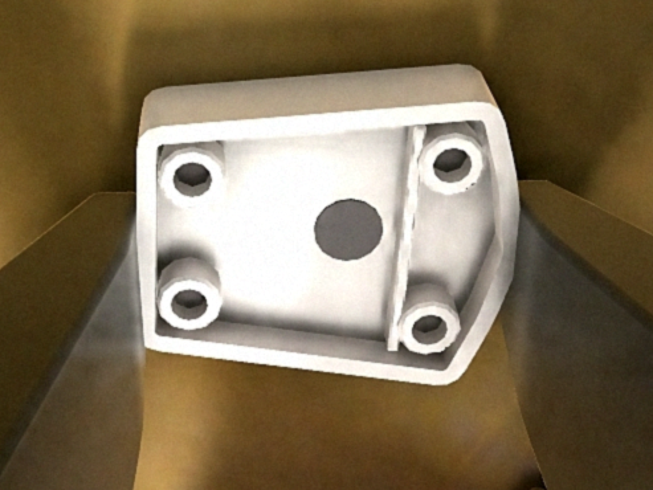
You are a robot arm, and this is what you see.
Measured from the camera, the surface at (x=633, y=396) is 8 centimeters away.
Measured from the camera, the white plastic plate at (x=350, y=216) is 10 centimeters away.
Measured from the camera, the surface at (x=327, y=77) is 10 centimeters away.
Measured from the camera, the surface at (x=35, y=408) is 7 centimeters away.
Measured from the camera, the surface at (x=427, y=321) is 11 centimeters away.
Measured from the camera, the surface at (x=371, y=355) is 11 centimeters away.
